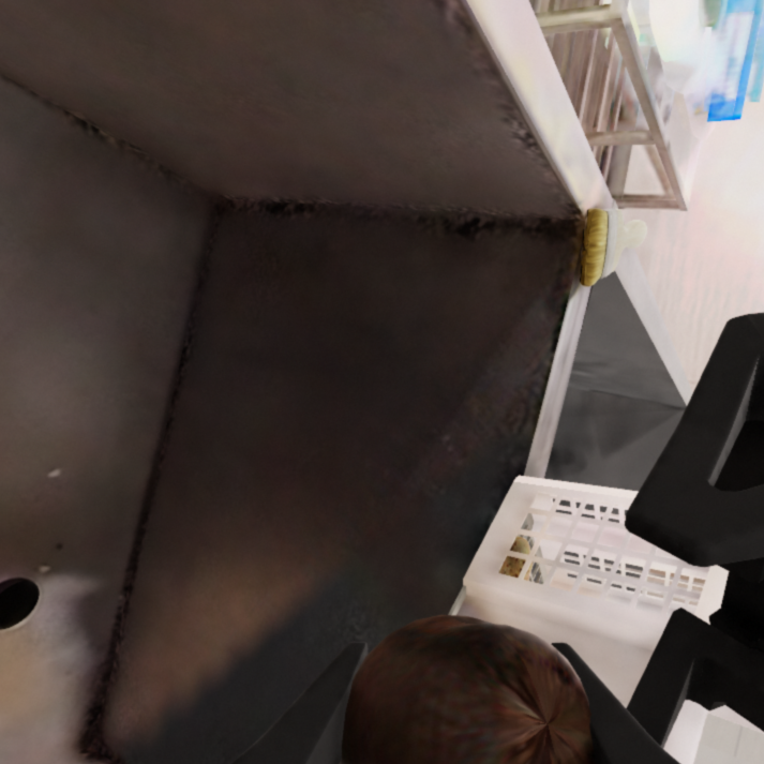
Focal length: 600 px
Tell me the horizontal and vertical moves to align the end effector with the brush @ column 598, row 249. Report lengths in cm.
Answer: 10.0 cm right, 3.2 cm up
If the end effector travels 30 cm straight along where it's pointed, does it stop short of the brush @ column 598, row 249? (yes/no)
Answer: Yes
